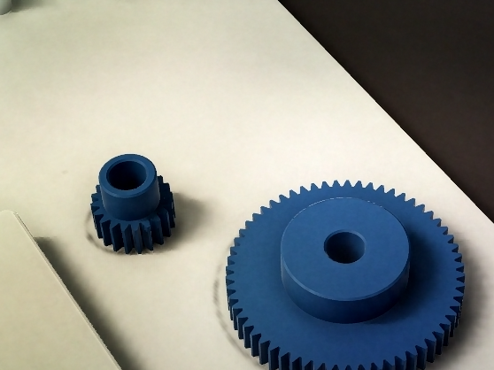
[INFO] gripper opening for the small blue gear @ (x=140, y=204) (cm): 2.2
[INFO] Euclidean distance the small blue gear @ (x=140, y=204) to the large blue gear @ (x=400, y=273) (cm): 7.3
